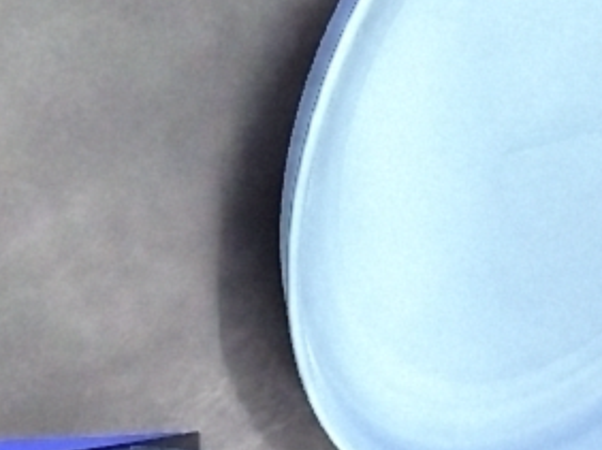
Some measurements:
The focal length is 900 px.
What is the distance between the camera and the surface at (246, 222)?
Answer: 202 millimeters
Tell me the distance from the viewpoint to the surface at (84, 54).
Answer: 169 millimeters
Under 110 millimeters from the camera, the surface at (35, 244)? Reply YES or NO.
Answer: NO
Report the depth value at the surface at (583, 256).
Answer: 261 millimeters
